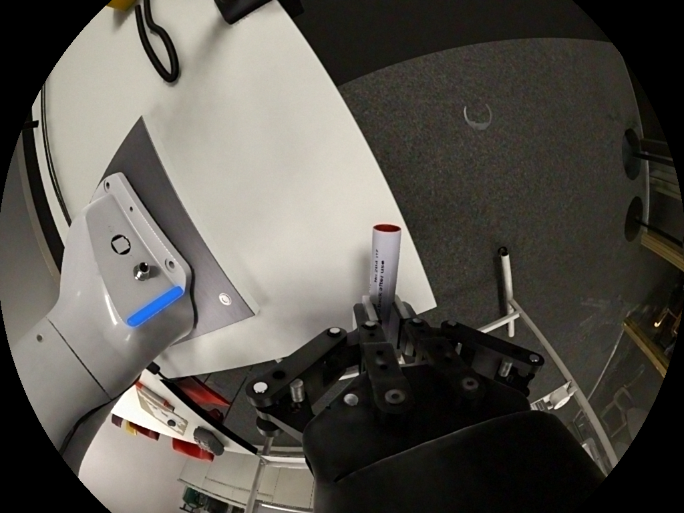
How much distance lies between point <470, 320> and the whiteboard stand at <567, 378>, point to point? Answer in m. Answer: 0.66 m.
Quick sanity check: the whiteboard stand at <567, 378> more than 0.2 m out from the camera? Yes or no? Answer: Yes.
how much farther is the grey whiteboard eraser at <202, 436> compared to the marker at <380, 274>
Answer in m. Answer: 0.33 m.
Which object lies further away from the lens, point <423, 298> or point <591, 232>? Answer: Point <591, 232>.
